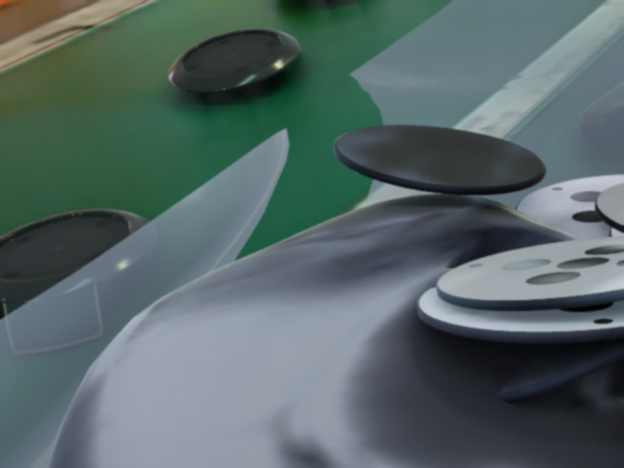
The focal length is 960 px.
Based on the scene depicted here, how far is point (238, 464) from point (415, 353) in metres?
0.054

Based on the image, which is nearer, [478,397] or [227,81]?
[478,397]

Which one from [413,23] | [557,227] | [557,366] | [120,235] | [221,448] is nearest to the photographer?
[221,448]

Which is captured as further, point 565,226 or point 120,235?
point 120,235

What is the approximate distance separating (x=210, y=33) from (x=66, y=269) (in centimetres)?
37.1

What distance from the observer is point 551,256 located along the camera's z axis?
219mm

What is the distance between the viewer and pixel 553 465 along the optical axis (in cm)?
16.5

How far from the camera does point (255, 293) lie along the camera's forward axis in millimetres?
215

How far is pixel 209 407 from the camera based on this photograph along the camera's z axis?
175 mm

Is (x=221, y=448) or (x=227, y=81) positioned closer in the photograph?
(x=221, y=448)

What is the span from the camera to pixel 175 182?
51.6 centimetres

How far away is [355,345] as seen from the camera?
0.198 metres

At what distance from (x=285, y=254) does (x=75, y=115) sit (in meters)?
0.426

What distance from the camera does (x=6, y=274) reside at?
416 mm

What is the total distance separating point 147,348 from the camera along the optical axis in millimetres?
196

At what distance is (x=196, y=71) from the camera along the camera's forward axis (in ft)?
2.030

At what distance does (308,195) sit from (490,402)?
11.90 inches

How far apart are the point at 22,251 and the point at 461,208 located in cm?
24.6

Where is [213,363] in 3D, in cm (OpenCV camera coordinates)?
(-1.9, 2.5, 18.8)

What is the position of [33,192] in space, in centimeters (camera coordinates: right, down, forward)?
(-15.5, -2.3, 53.4)

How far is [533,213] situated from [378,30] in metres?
0.418

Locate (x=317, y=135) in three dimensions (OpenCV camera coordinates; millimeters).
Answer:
(3, -56, 542)

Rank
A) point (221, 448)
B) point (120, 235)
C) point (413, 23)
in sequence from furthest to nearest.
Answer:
1. point (413, 23)
2. point (120, 235)
3. point (221, 448)
